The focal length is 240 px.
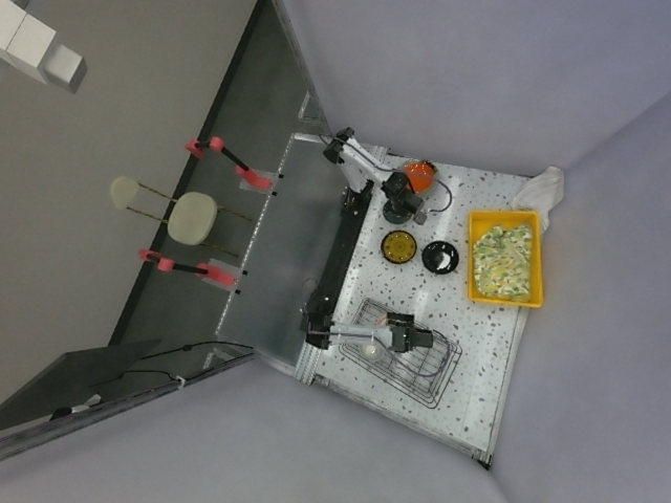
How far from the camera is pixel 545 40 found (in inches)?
23.19

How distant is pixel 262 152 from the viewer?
2388 millimetres

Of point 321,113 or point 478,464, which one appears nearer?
point 478,464

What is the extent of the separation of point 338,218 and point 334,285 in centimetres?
33.4

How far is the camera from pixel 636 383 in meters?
0.478

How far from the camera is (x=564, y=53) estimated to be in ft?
1.975

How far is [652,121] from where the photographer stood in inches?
24.57

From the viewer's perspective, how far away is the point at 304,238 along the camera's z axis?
3.997 ft

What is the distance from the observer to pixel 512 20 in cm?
57.5

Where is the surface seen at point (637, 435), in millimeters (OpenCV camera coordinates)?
(568, 346, 449)

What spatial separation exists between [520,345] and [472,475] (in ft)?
1.574

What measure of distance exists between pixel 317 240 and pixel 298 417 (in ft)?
2.400

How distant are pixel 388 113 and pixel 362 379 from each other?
3.705 ft

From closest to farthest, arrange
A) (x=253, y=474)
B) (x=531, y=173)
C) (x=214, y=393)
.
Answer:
(x=253, y=474), (x=214, y=393), (x=531, y=173)

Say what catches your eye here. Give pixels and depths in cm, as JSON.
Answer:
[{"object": "black plate", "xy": [436, 253], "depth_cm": 105.4}, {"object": "yellow patterned plate", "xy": [394, 245], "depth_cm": 109.6}, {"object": "lemon patterned cloth", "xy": [504, 254], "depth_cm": 91.8}, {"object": "chair", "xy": [187, 216], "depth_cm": 186.3}, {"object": "white cloth", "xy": [532, 198], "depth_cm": 98.5}, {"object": "yellow plastic tray", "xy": [482, 217], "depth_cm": 102.5}]

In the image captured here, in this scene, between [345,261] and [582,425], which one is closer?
[582,425]

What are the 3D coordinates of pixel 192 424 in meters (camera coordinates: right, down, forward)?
(-0.377, 0.457, 0.629)

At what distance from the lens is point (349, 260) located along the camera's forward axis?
114.2cm
